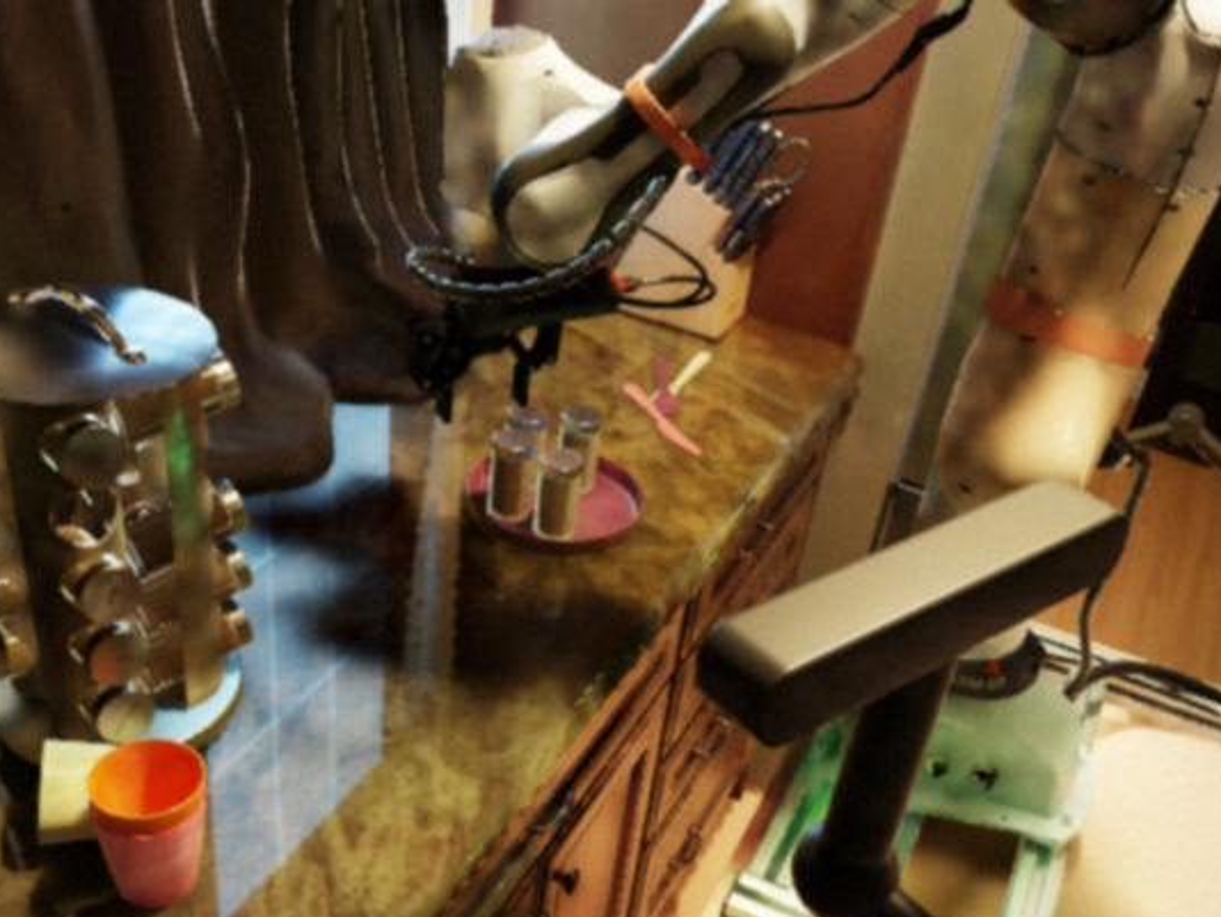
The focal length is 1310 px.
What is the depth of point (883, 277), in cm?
182.3
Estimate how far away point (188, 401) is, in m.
0.919
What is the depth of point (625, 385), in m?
1.668
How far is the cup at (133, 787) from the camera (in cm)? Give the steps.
Actual span ≈ 7.6 cm
Edges: (87, 787), (202, 787)
Span in pixels = 202 − 87 = 115 px
Depth = focal length × actual span ÷ span in pixels = 1310 × 7.6 ÷ 115 = 86.6 cm
